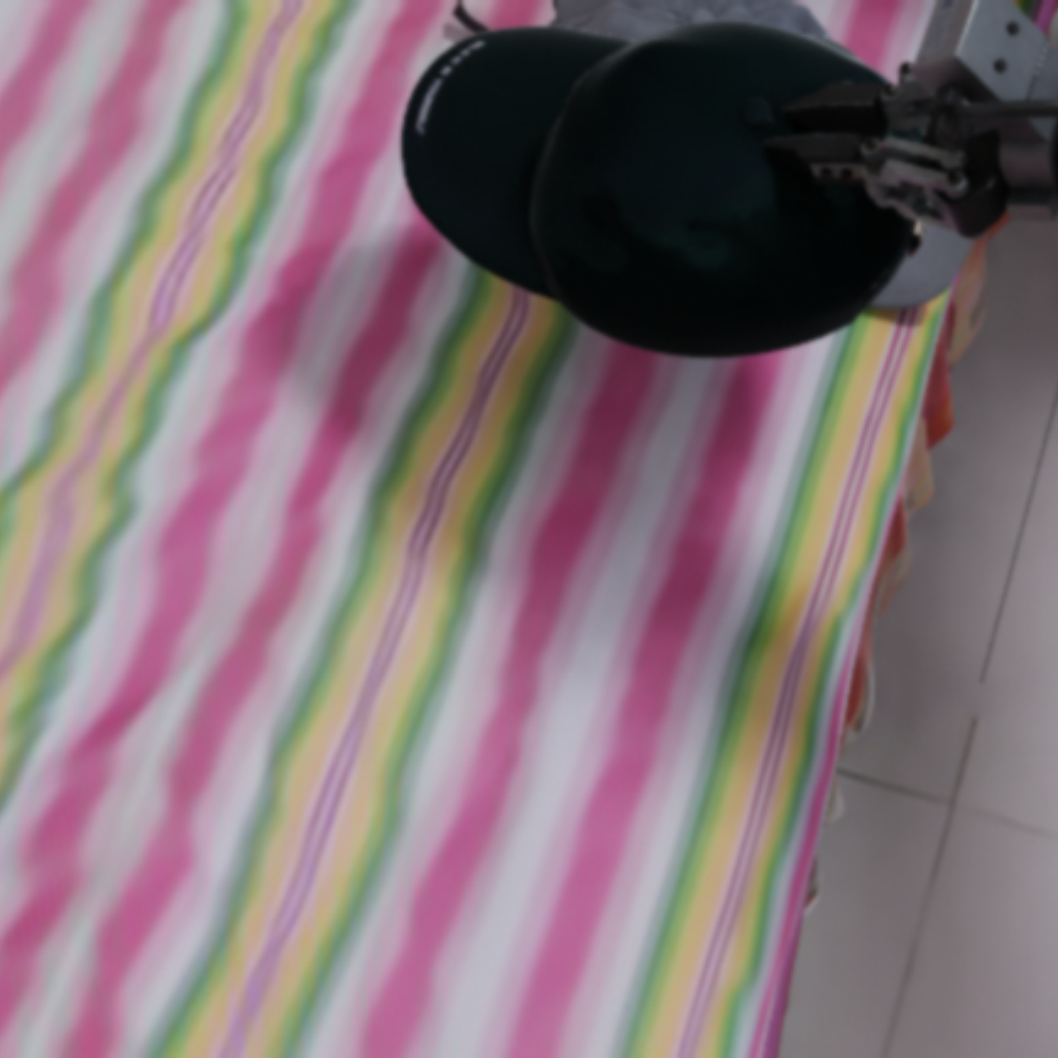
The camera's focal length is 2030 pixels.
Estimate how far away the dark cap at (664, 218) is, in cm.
98.3
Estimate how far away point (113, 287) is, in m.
1.207
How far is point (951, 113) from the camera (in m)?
0.827
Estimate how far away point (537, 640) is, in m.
1.110
